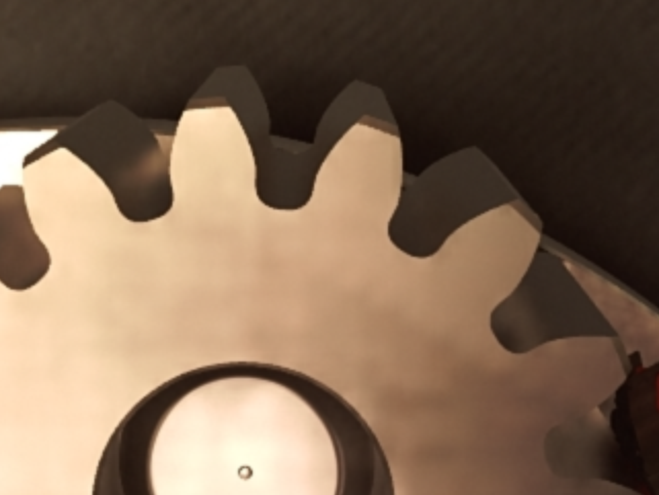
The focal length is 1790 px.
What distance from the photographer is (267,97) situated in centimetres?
12.8

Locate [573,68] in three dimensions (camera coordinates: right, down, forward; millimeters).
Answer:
(18, -13, 128)

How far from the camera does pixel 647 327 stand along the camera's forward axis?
12.3cm

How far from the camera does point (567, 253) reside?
12.5cm

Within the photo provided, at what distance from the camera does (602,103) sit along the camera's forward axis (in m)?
0.128

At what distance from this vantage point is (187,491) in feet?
0.322

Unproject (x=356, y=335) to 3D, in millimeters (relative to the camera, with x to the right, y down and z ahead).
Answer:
(1, 4, 91)

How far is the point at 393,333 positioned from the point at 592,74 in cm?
4.4

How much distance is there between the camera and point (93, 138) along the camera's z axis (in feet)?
0.318

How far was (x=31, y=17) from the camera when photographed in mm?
127

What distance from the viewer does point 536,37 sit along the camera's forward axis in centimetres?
12.8

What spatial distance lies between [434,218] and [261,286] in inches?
0.49

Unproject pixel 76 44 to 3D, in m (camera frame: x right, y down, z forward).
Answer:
(-0.018, -0.015, 0.127)

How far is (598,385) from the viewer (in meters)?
0.091
